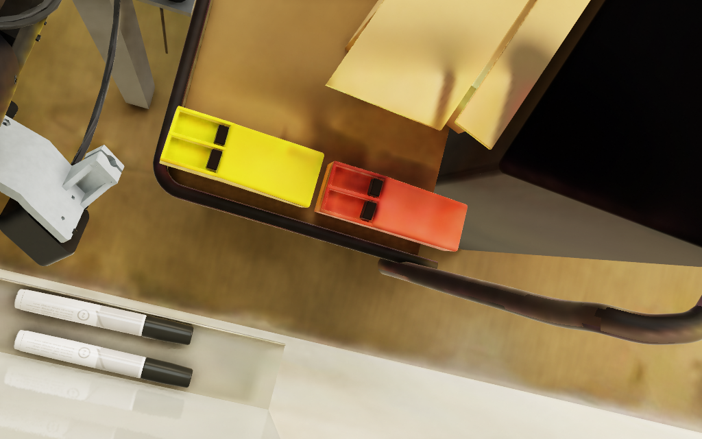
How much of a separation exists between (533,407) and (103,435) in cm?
99.9

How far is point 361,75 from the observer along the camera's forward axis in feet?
2.05

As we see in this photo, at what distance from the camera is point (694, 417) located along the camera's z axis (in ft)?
5.38

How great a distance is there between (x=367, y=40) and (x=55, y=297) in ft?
1.05

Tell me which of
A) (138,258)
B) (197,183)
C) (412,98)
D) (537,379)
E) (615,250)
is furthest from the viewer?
(537,379)

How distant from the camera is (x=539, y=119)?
2.219 feet

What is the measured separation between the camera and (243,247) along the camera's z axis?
146.3 cm

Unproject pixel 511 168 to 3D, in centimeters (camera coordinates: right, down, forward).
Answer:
(13.7, -4.4, 67.2)

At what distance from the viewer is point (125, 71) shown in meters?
1.11

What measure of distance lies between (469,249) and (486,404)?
1.139 feet

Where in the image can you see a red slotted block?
(339,200)

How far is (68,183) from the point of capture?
47.4 centimetres

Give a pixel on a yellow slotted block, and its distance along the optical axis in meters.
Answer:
(196, 153), 0.696 meters

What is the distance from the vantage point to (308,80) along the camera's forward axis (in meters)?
0.76

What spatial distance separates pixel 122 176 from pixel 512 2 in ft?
3.12

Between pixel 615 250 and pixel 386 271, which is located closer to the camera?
pixel 386 271

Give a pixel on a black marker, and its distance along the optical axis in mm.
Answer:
[101,359], 626 mm

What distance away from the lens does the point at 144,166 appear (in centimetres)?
143.0

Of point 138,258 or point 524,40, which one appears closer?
point 524,40

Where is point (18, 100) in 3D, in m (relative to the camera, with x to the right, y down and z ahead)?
(-0.587, -0.210, 1.389)
